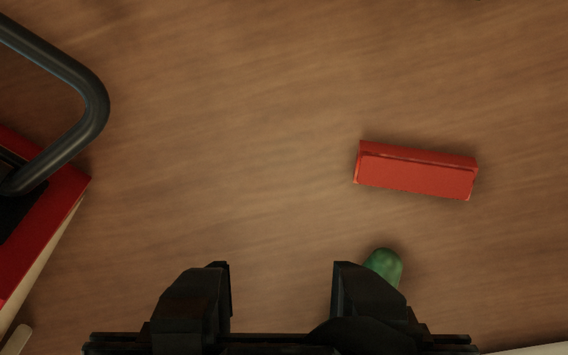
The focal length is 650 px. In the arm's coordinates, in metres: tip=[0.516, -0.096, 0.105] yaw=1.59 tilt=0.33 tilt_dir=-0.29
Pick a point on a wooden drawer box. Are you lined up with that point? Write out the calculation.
Wooden drawer box: at (15, 339)
Spot straight below the gripper: (301, 177)
Gap right in the image ≈ -0.140 m
Gap up in the image ≈ -0.090 m
Image right, in the arm's axes = (cos(yaw), sin(yaw)) = (cos(1.59), sin(1.59)) = (-0.019, 1.000)
Image up, in the arm's axes = (-sin(yaw), cos(yaw)) = (-1.000, -0.019)
Move = gap right · image right + gap up · image up = -0.140 · (-0.019, 1.000) + (-0.090) · (-1.000, -0.019) = (0.093, -0.138) m
Goal = tip + move = (0.516, -0.096) + (0.093, -0.138) = (0.609, -0.234) m
Length of the move = √(0.093² + (-0.138)²) = 0.166 m
Lined up (within 0.02 m)? 0.166 ≥ 0.02, so no
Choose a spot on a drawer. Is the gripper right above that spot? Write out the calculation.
Drawer: at (39, 219)
Spot straight below the gripper: (301, 177)
Gap right in the image ≈ -0.098 m
Gap up in the image ≈ 0.000 m
Image right, in the arm's axes = (cos(yaw), sin(yaw)) = (cos(1.59), sin(1.59)) = (-0.019, 1.000)
Image up, in the arm's axes = (-sin(yaw), cos(yaw)) = (-1.000, -0.019)
Move = gap right · image right + gap up · image up = -0.098 · (-0.019, 1.000) + 0.000 · (-1.000, -0.019) = (0.002, -0.098) m
Goal = tip + move = (0.516, -0.096) + (0.002, -0.098) = (0.518, -0.194) m
Length of the move = √(0.002² + (-0.098)²) = 0.098 m
Lined up (within 0.02 m)? 0.098 ≥ 0.02, so no
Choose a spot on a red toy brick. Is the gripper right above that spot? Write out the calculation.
Red toy brick: at (369, 165)
Spot straight below the gripper: (301, 177)
Gap right in the image ≈ 0.028 m
Gap up in the image ≈ 0.013 m
Image right, in the arm's axes = (cos(yaw), sin(yaw)) = (cos(1.59), sin(1.59)) = (-0.019, 1.000)
Image up, in the arm's axes = (-sin(yaw), cos(yaw)) = (-1.000, -0.019)
Move = gap right · image right + gap up · image up = 0.028 · (-0.019, 1.000) + 0.013 · (-1.000, -0.019) = (-0.014, 0.028) m
Goal = tip + move = (0.516, -0.096) + (-0.014, 0.028) = (0.502, -0.068) m
Length of the move = √((-0.014)² + 0.028²) = 0.031 m
Lined up (within 0.02 m)? 0.031 ≥ 0.02, so no
